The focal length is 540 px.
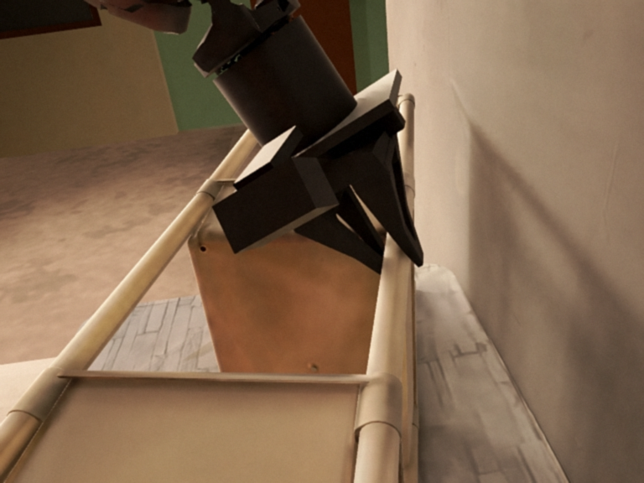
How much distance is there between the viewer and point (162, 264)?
0.344 metres

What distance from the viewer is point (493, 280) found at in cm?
59.0

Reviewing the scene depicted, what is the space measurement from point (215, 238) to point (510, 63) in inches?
11.54

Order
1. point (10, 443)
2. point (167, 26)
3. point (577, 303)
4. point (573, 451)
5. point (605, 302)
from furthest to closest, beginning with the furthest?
1. point (573, 451)
2. point (577, 303)
3. point (605, 302)
4. point (167, 26)
5. point (10, 443)

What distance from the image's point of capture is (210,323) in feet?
1.379

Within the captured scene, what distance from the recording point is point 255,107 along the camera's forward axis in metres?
0.271

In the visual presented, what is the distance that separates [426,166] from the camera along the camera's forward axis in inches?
32.79

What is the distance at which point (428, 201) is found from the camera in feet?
2.787

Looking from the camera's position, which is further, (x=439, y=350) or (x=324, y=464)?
(x=439, y=350)

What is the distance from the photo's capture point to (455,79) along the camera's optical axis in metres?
0.624

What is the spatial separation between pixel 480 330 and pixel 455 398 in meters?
0.115

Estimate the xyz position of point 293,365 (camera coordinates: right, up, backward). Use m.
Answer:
(-0.022, -0.098, -0.430)

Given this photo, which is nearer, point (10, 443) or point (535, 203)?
point (10, 443)

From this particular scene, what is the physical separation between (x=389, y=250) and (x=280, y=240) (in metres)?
0.088

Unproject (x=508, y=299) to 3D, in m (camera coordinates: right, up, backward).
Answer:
(0.190, -0.059, -0.551)

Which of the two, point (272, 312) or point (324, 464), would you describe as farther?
point (272, 312)

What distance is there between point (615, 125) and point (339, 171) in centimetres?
17.7

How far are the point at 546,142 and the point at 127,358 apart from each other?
0.541 meters

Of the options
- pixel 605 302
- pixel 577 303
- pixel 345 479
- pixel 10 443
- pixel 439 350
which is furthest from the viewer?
pixel 439 350

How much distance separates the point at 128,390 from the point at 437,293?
535mm

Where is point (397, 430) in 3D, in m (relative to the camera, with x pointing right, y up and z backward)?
(0.029, -0.072, -0.206)

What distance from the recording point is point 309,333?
16.19 inches

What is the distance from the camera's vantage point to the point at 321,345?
16.35 inches
